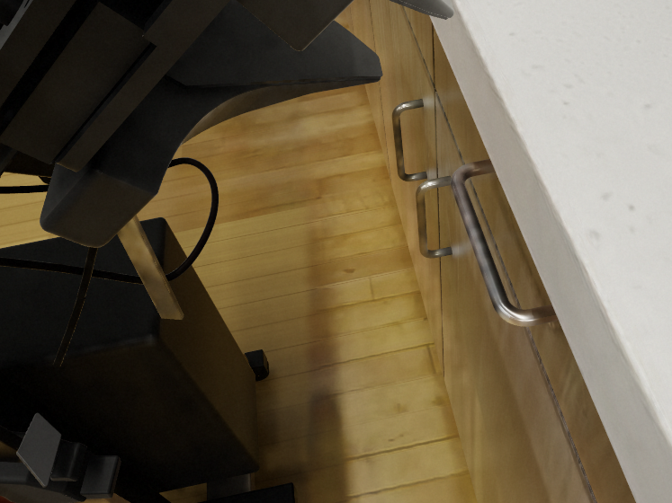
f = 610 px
**Need depth of pixel [153, 224] from the camera.
A: 16.7cm B: 66.5cm C: 8.4cm D: 33.3cm**
B: 66.5cm

**Need depth of pixel [246, 118] from the camera.
A: 154.2cm B: 331.8cm**
A: 154.2cm

**Need depth of pixel [661, 36] from the camera.
A: 13.8cm B: 20.0cm**
B: 20.0cm

**Need depth of pixel [336, 109] from the camera.
A: 151.4cm B: 71.9cm**
A: 151.4cm

**Need depth of pixel [178, 124] from the camera.
A: 2.5cm B: 11.4cm C: 5.3cm**
B: 11.4cm

**Need depth of pixel [668, 251] from the camera.
A: 47.0cm B: 14.8cm C: 26.4cm D: 8.3cm**
B: 14.8cm

**Find the distance between pixel [661, 36] and pixel [246, 118].
A: 77.6cm B: 255.7cm C: 140.8cm**
C: 140.8cm

